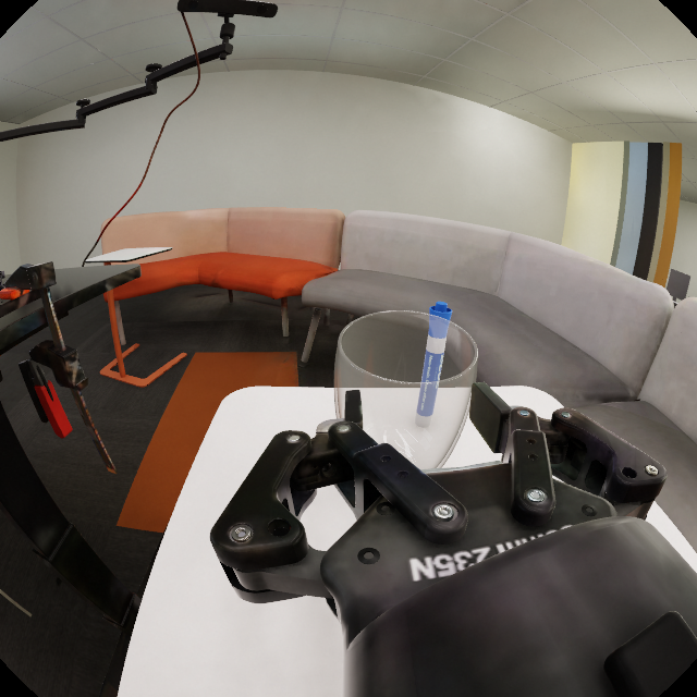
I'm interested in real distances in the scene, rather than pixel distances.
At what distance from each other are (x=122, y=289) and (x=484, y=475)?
6.640 ft

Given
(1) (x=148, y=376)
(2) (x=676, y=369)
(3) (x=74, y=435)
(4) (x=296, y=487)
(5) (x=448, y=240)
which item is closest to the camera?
(4) (x=296, y=487)

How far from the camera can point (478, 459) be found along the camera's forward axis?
0.842 feet

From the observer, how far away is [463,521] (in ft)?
0.209

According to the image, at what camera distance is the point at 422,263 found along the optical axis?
6.201 feet

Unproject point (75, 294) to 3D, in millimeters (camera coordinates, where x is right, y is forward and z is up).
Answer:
(-295, 256, 58)

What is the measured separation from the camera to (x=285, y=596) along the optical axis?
0.069 meters

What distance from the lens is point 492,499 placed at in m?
0.076

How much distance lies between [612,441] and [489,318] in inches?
50.45

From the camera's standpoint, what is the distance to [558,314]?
1263 millimetres

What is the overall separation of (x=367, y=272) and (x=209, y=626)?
5.959 ft

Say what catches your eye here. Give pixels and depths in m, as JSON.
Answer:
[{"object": "side table", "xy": [125, 378], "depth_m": 1.397}]

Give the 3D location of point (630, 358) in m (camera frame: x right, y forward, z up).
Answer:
(1.014, 0.846, -0.037)

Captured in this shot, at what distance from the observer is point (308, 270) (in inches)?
73.31

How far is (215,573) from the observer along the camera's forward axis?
146 millimetres

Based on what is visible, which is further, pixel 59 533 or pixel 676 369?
pixel 676 369

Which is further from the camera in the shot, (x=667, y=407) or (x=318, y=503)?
(x=667, y=407)

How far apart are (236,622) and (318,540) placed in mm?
75
